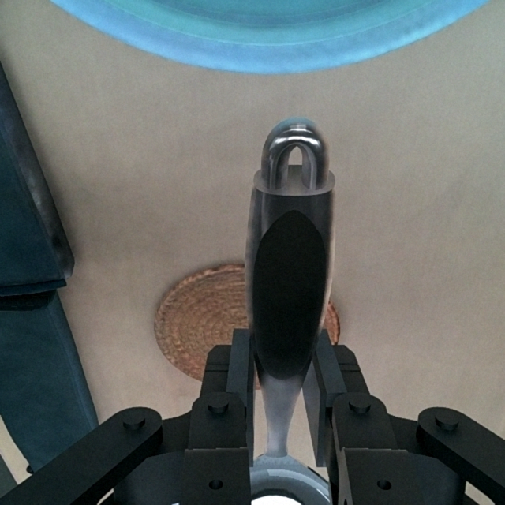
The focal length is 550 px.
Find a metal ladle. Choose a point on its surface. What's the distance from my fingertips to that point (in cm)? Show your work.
Where the fingertips would meet: at (280, 367), depth ~ 16.4 cm
Metal ladle: at (303, 293), depth ~ 10.8 cm
Forward = object depth - fingertip depth = 10.8 - 16.4 = -5.6 cm
Right of the fingertips ~ 0.2 cm
Down from the fingertips ~ -2.6 cm
Straight-line distance = sqrt(forward**2 + right**2 + down**2) = sqrt((-5.6)**2 + 0.2**2 + (-2.6)**2) = 6.2 cm
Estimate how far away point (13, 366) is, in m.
0.447
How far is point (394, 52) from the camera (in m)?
0.301
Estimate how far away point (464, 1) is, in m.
0.197
